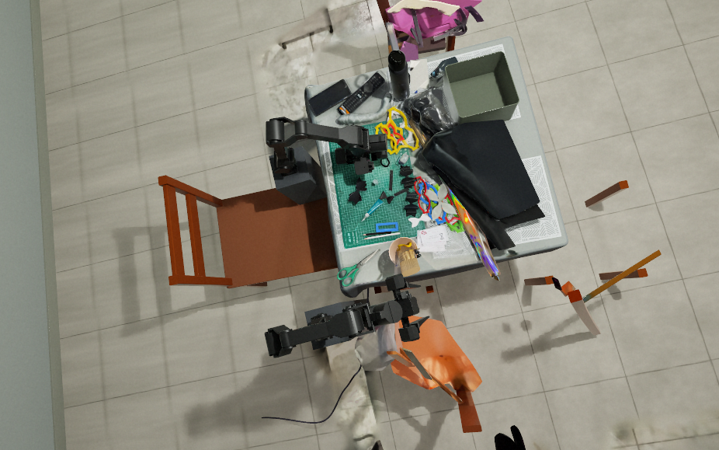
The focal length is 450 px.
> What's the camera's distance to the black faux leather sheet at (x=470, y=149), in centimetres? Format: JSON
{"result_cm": 158}
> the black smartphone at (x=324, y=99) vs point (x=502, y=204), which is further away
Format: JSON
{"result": "black smartphone at (x=324, y=99)"}
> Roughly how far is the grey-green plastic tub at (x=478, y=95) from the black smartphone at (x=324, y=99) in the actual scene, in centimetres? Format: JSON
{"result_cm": 59}
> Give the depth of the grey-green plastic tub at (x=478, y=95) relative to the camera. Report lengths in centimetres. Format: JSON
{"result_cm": 168}
